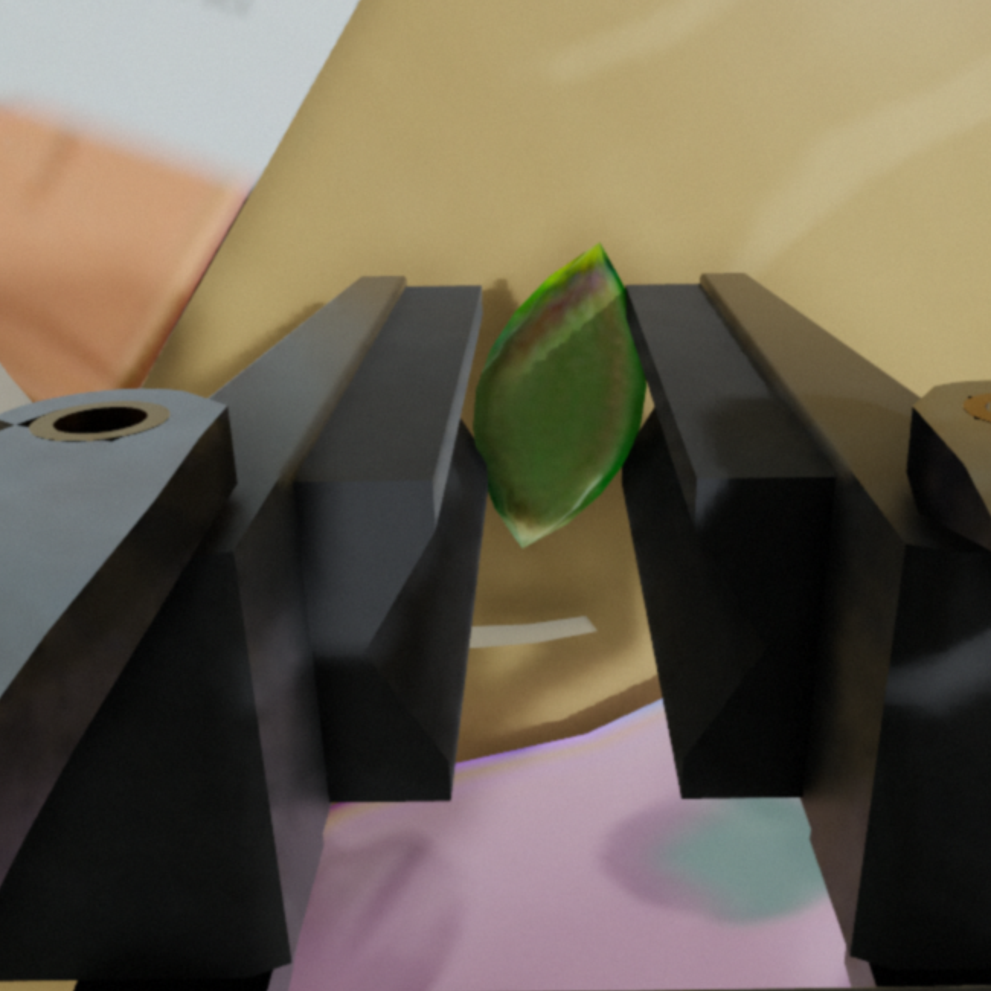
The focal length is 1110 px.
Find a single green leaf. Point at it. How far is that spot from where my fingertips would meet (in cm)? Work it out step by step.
Where the fingertips would meet: pixel (554, 393), depth ≈ 11.2 cm
Single green leaf: pixel (581, 366), depth ≈ 11.0 cm
Forward = object depth - fingertip depth = 11.0 - 11.2 = -0.2 cm
Right of the fingertips ≈ 0.3 cm
Down from the fingertips ≈ -0.2 cm
Straight-line distance = √(forward² + right² + down²) = √((-0.2)² + 0.3² + (-0.2)²) = 0.4 cm
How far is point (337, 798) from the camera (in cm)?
6.8
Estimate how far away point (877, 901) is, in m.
0.06
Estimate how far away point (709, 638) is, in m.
0.07
